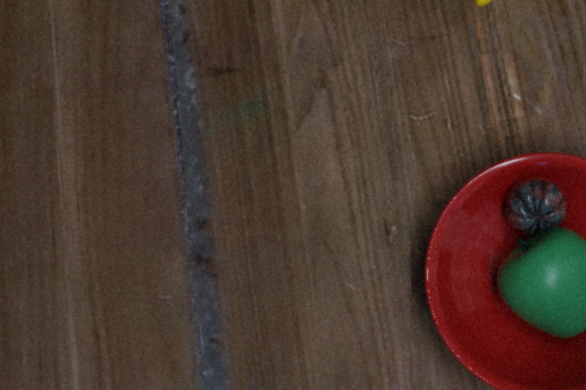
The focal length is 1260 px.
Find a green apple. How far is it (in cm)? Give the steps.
Pixel: (539, 272)
Edges: (535, 234), (565, 337)
Span in pixels = √((565 - 535)² + (337 - 234)²) = 107 px
Real span ≈ 7.1 cm
Distance from the camera = focal length × real span / span in pixels = 1260 × 7.1 / 107 = 83.6 cm
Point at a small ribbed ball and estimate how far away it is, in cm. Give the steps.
Pixel: (545, 212)
Edges: (507, 216), (563, 193)
Span in pixels = √((563 - 507)² + (216 - 193)²) = 61 px
Real span ≈ 4.1 cm
Distance from the camera = focal length × real span / span in pixels = 1260 × 4.1 / 61 = 84.7 cm
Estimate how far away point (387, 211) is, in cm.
90.6
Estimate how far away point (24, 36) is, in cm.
95.8
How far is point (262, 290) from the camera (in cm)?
89.8
